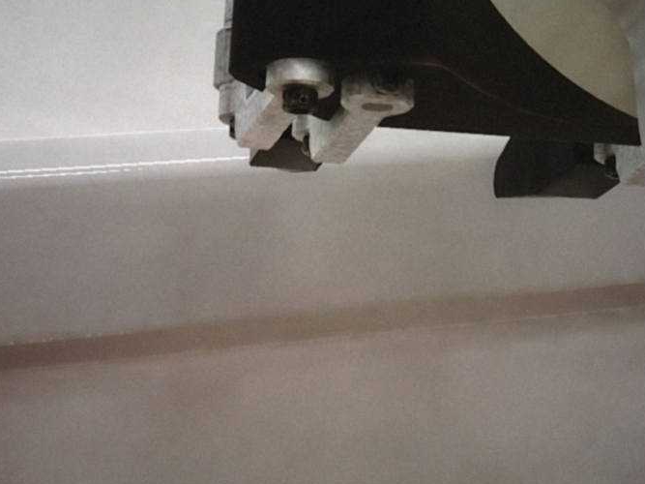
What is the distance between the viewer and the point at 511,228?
19.81 inches

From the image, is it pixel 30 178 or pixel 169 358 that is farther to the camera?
pixel 169 358

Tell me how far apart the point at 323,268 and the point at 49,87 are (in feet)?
1.151

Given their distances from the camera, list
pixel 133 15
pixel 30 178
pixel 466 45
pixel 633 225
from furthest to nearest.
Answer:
pixel 133 15 > pixel 633 225 > pixel 30 178 > pixel 466 45

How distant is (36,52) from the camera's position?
0.812 meters

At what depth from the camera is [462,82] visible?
33.9 centimetres

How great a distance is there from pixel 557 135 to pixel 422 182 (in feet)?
0.397

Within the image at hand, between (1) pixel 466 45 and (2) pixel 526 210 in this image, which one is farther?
(2) pixel 526 210

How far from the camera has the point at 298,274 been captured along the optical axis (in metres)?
0.482

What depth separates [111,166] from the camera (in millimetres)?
451

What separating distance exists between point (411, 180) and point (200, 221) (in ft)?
0.162

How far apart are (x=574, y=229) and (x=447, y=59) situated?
7.87 inches

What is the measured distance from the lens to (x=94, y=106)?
825 millimetres

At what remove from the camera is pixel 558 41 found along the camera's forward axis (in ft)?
0.802

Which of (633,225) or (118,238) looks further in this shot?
(633,225)

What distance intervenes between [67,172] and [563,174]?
4.01 inches

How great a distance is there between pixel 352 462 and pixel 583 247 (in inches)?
3.02

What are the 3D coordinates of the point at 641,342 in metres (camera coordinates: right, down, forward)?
(0.080, 0.025, 0.562)

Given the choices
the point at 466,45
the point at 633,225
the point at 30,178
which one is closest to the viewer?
the point at 466,45

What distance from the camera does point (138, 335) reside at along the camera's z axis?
19.92 inches

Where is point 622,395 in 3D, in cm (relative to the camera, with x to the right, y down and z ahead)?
(7.6, 3.9, 56.7)

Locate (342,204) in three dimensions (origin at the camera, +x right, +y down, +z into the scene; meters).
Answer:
(0.004, -0.008, 0.479)

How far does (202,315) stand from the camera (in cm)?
47.6
